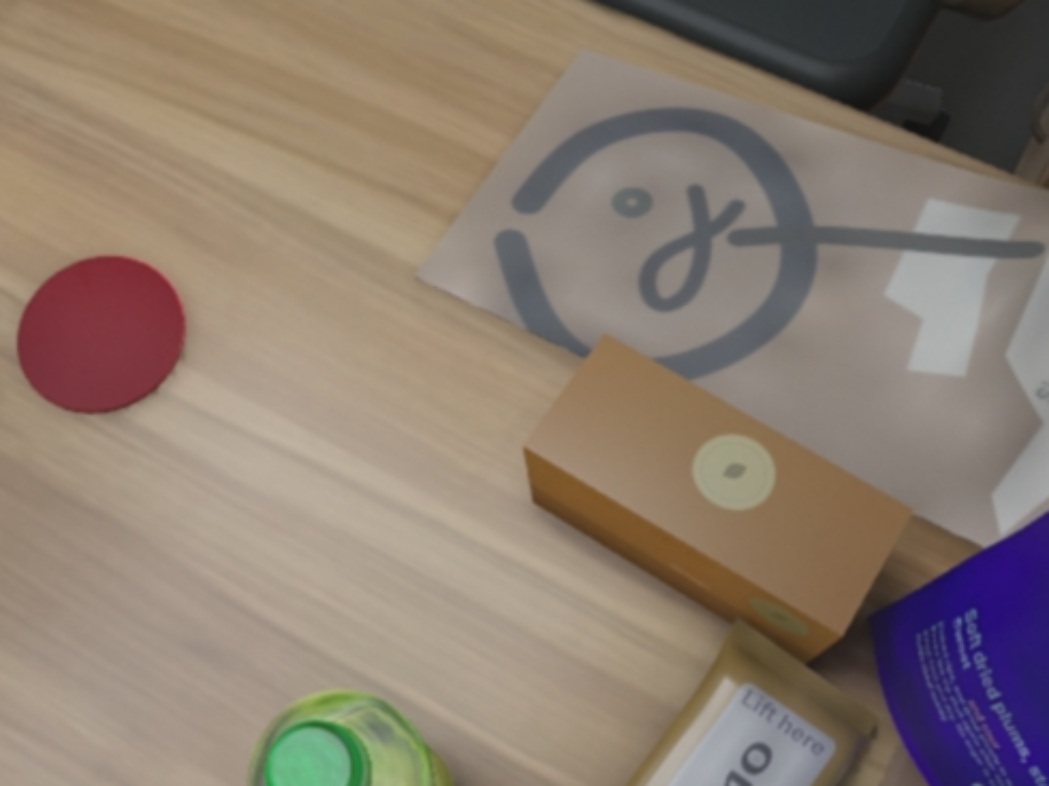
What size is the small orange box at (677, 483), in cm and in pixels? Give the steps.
True size: about 14.7 cm
Edges: (549, 409), (867, 592)
Size in the image = sqrt((867 - 549)^2 + (592 - 409)^2) = 367 px
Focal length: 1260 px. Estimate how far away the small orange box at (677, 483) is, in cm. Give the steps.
Distance = focal length * true size / size in the image = 1260 * 14.7 / 367 = 50.5 cm
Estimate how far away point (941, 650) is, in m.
0.517
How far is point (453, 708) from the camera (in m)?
0.575
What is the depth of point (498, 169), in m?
0.663
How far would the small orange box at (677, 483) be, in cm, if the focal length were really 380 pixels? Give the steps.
Distance = focal length * true size / size in the image = 380 * 14.7 / 367 = 15.2 cm
